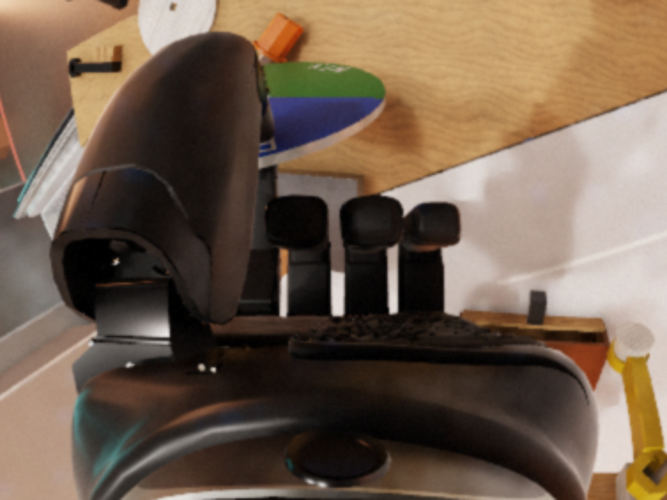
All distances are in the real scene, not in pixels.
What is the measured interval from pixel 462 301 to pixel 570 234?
0.355 feet

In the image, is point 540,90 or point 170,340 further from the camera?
point 540,90

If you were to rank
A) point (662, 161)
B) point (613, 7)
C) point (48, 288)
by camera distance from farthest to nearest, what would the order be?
point (48, 288) > point (662, 161) > point (613, 7)

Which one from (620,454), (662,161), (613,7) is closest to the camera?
(613,7)

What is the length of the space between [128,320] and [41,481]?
266 millimetres

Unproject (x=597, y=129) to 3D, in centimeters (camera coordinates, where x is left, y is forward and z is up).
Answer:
(-18.7, 20.5, 7.9)

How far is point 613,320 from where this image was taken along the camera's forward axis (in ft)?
0.828

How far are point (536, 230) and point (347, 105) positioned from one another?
18.3 centimetres

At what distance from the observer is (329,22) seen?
0.250 meters

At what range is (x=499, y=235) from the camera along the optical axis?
270 mm

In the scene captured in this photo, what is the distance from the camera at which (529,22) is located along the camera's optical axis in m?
0.194

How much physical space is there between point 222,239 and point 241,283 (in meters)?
0.016

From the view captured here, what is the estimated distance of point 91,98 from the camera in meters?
0.403

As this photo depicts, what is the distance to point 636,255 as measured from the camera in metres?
0.225

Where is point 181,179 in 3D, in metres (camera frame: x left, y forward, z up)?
(0.019, 0.043, 0.009)

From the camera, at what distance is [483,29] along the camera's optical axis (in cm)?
20.9

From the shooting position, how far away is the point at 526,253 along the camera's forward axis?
26.6cm

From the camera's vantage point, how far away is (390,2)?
226 millimetres

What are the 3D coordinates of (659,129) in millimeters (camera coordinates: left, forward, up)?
(-235, 182, 78)

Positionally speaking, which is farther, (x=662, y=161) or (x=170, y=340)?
(x=662, y=161)

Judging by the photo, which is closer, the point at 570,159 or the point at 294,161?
the point at 570,159

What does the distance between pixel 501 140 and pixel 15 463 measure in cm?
41.7

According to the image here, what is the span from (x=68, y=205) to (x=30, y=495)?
28.1 cm
